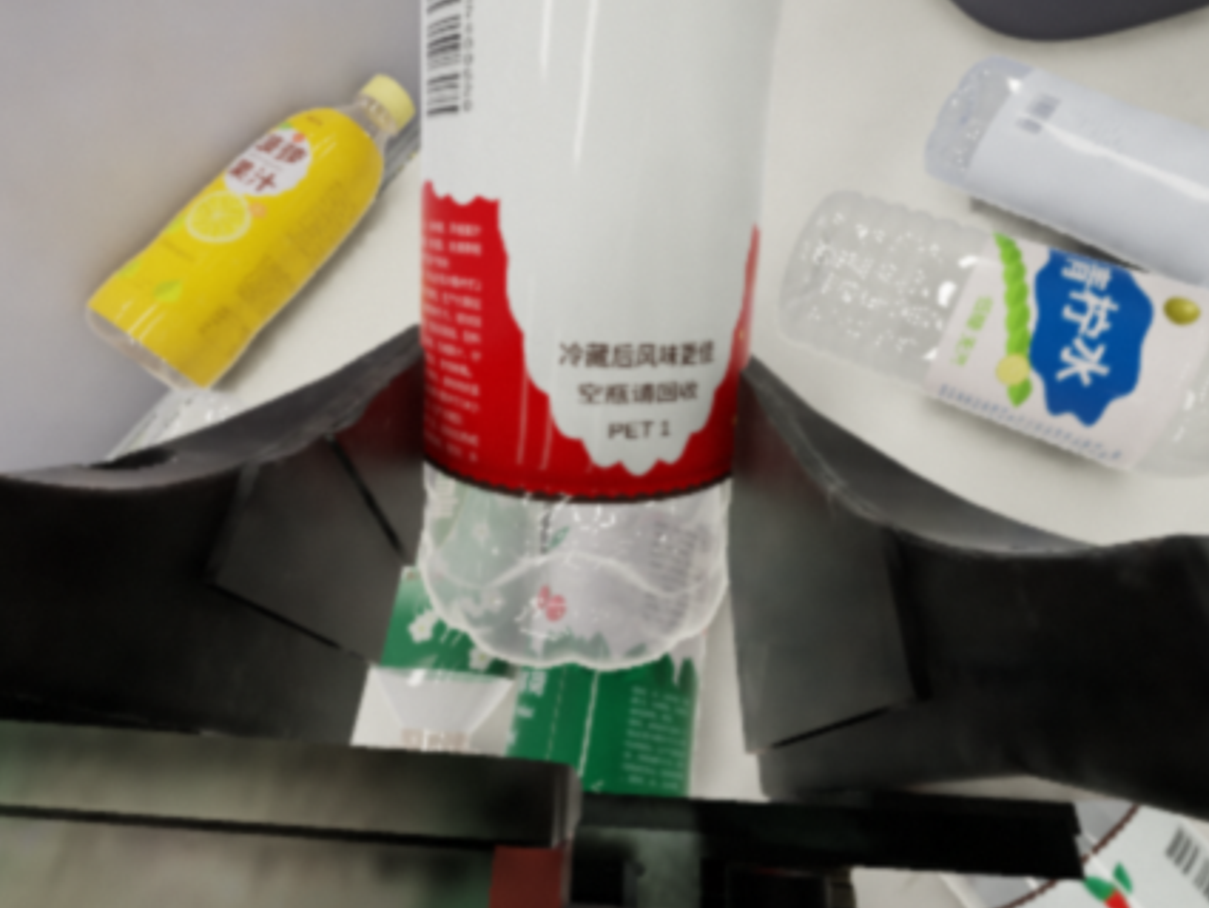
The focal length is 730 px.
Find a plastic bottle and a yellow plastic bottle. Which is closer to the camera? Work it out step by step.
Plastic bottle: at (601, 362), depth: about 11.2 cm
Yellow plastic bottle: at (234, 240), depth: about 37.0 cm
Depths: 11.2 < 37.0
Closer to the camera: plastic bottle
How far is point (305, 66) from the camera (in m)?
0.413
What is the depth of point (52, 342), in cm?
36.8
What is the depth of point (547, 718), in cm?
22.8
